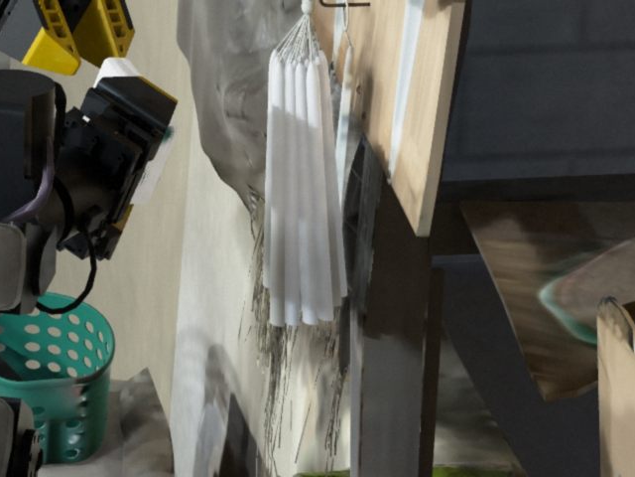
Question: Estimate depth: the spot at pixel (633,311).
Answer: 1.92m

Question: I'd like to know the distance between the spot at pixel (18,154) and the spot at pixel (447,2).
Answer: 0.32m

Question: Quick one: depth of the spot at pixel (343,113)?
Answer: 2.25m

Question: What is the depth value of the spot at pixel (58,207)?
Answer: 1.98m

